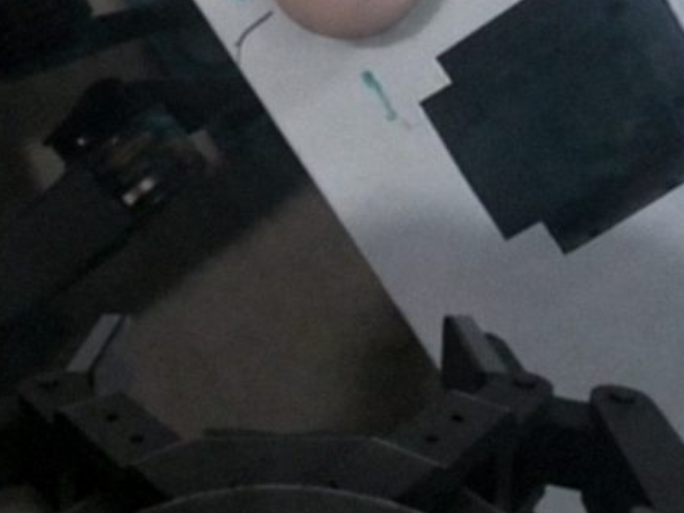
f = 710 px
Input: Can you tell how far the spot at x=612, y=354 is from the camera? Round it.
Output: It's roughly 48 cm from the lens.
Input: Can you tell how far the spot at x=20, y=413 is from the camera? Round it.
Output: It's roughly 15 cm from the lens.
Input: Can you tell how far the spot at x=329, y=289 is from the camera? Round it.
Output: It's roughly 124 cm from the lens.
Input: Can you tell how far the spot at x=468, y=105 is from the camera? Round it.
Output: It's roughly 43 cm from the lens.
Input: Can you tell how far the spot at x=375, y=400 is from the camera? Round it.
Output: It's roughly 131 cm from the lens.
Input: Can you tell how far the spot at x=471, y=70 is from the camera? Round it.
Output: It's roughly 42 cm from the lens.
